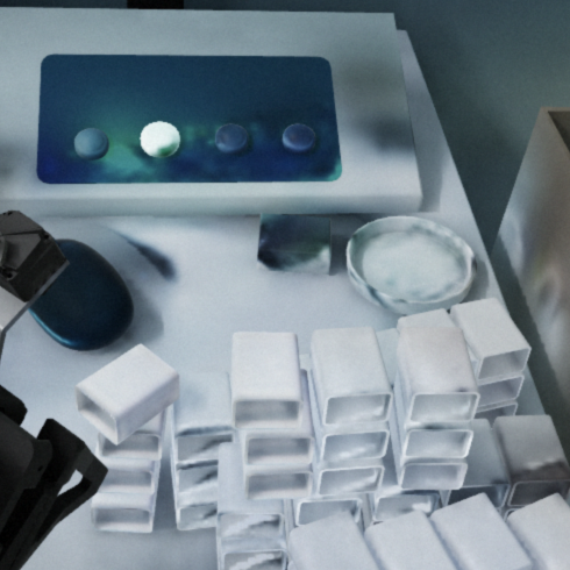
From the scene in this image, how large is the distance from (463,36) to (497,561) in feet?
2.283

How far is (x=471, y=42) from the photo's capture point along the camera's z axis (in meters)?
1.101

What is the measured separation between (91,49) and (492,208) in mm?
586

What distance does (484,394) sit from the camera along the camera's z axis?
66.8 centimetres

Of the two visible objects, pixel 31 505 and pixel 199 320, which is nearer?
pixel 31 505

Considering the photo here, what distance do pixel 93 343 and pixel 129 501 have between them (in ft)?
0.441

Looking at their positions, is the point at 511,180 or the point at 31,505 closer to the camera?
the point at 31,505

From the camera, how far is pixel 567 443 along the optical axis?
0.753m

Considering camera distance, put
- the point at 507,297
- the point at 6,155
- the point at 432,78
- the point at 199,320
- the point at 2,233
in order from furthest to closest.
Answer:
1. the point at 432,78
2. the point at 507,297
3. the point at 6,155
4. the point at 199,320
5. the point at 2,233

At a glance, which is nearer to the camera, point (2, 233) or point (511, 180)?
point (2, 233)

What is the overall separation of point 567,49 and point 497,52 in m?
0.077

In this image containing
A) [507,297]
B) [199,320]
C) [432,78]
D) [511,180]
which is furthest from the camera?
[511,180]

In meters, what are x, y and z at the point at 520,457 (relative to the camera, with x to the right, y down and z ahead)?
(0.129, 0.094, 0.578)

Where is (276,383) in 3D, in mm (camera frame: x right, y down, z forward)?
(-4, 48, 515)

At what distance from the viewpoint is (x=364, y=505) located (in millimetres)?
590

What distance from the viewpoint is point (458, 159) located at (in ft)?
3.961

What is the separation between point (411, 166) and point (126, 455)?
1.183 feet

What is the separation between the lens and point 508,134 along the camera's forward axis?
1.189m

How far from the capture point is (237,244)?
795 millimetres

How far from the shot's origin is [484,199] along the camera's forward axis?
1252 millimetres

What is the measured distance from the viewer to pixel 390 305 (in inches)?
29.46

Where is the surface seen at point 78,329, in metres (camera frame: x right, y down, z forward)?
(-0.133, 0.029, 0.686)

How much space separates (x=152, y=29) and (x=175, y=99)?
0.072m
